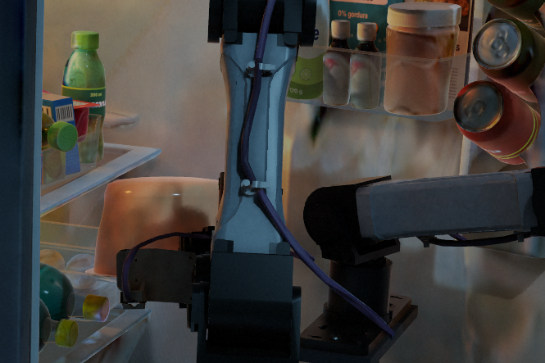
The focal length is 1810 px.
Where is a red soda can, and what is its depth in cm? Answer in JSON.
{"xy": [494, 111], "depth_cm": 187.0}
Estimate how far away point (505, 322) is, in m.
2.033
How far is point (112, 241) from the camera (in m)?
1.924
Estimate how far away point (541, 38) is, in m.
1.906
